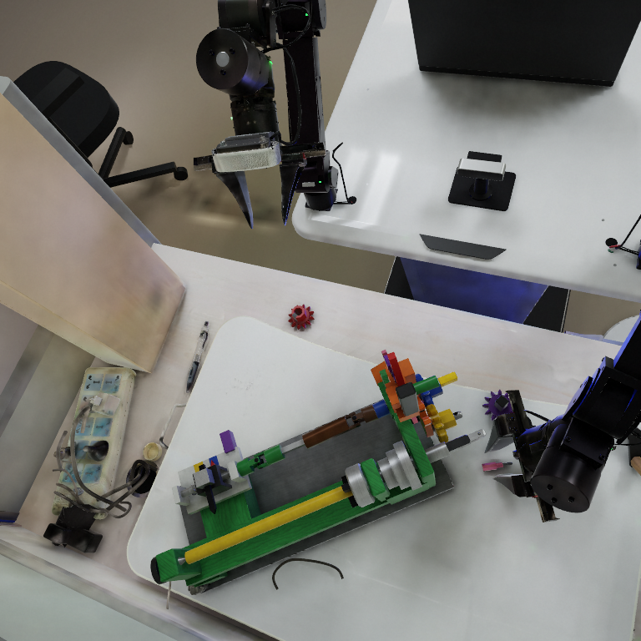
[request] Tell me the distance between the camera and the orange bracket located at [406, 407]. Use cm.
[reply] 57.4 centimetres
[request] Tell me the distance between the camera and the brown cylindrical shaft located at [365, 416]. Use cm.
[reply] 74.8 centimetres
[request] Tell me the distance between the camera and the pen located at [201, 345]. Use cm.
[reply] 102.9 centimetres
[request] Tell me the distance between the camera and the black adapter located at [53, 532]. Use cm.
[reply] 89.6 centimetres
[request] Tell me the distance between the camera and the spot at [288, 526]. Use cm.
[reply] 75.5 centimetres
